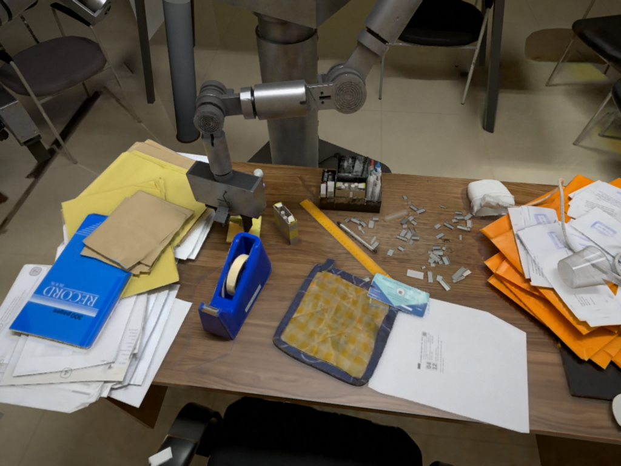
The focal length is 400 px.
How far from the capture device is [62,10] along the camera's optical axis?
203.7cm

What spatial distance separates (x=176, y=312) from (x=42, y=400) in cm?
26.5

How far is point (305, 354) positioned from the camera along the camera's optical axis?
0.761 meters

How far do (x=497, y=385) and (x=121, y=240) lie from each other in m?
0.812

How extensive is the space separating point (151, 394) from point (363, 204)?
983mm

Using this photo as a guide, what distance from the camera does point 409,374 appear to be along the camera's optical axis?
74.1cm

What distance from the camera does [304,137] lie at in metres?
1.186

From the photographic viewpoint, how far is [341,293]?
32.79 inches

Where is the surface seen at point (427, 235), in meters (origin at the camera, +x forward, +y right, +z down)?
(0.937, 0.277, 0.005)

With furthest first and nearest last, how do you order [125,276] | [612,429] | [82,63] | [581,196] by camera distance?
[82,63] > [581,196] > [125,276] > [612,429]

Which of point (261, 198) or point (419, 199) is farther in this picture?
point (419, 199)

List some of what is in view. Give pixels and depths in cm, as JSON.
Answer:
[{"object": "blue card", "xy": [416, 302], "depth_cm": 82.6}, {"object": "blue tape dispenser", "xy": [222, 322], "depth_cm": 73.5}, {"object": "blue record book", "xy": [71, 319], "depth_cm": 77.7}, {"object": "white paper", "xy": [49, 351], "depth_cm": 75.1}, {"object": "yellow checkered cloth mat", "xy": [318, 315], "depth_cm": 80.5}]

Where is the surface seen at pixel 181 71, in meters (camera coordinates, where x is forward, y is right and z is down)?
(1.993, -0.650, -0.808)

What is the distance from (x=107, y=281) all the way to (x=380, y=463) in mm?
734

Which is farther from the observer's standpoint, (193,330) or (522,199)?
(522,199)

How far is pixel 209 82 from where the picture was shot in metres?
0.721

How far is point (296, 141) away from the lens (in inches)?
46.72

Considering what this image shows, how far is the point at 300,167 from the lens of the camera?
1.085 m
